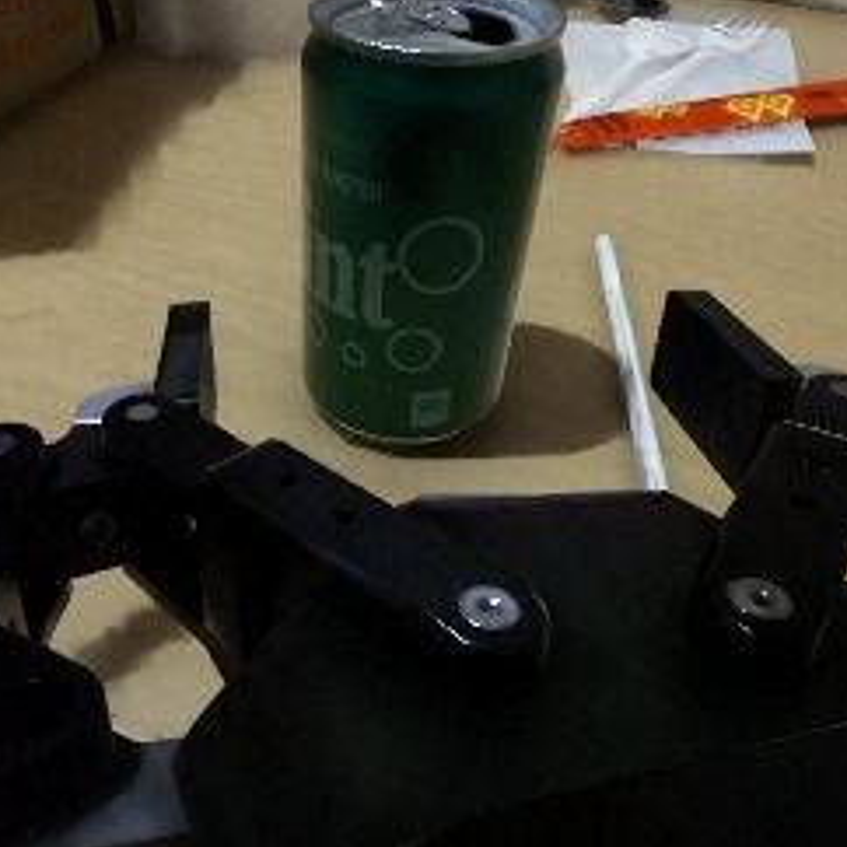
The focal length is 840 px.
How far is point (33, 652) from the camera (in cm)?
7.8
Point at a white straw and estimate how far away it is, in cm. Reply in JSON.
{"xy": [614, 292], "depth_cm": 27.2}
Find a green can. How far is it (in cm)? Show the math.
Location: (414, 201)
Edge pixels: (301, 208), (538, 208)
Size in the image = 538 - 301 = 237 px
Real size ≈ 5.4 cm
Depth = focal length · real size / size in the image = 840 · 5.4 / 237 = 19.1 cm
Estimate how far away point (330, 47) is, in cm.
16.9
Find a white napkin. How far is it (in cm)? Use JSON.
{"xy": [579, 54], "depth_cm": 44.9}
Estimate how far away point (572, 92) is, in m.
0.41
